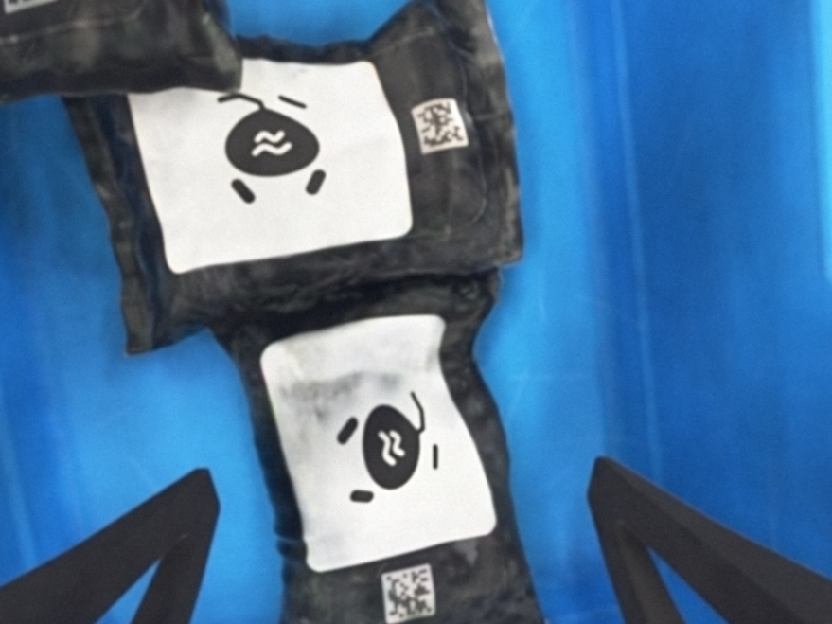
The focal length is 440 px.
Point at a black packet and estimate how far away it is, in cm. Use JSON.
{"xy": [404, 552], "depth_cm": 12.3}
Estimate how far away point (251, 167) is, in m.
0.113
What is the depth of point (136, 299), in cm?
12.7
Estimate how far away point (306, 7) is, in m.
0.140
